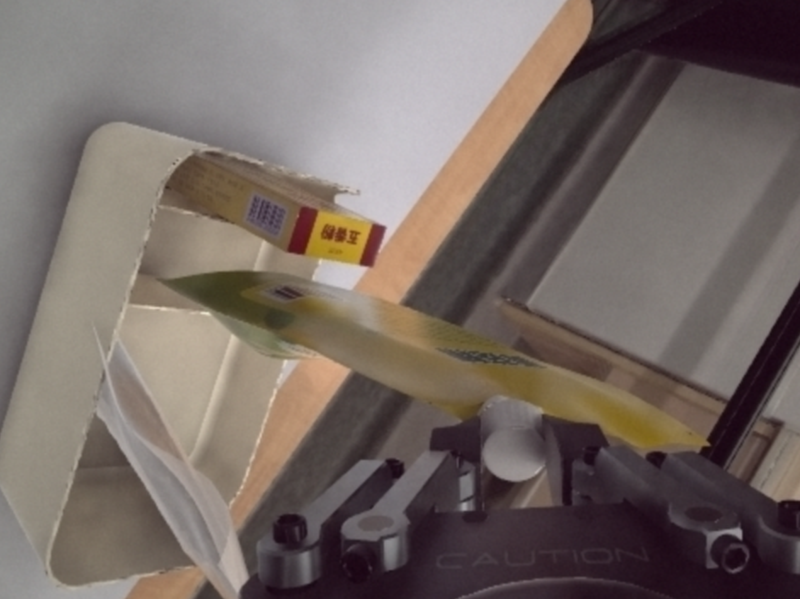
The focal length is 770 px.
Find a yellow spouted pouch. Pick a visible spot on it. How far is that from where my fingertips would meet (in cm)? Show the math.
Where the fingertips would meet: at (510, 424), depth: about 23.4 cm
Yellow spouted pouch: at (464, 380), depth: about 25.4 cm
Ahead = object depth - fingertip depth = 25.4 - 23.4 = 2.0 cm
Right of the fingertips: about -1.4 cm
Down from the fingertips: about -1.1 cm
Total distance = sqrt(ahead^2 + right^2 + down^2) = sqrt(2.0^2 + (-1.4)^2 + (-1.1)^2) = 2.7 cm
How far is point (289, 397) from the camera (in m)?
0.591
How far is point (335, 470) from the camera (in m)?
1.578
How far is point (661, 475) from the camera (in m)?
0.138
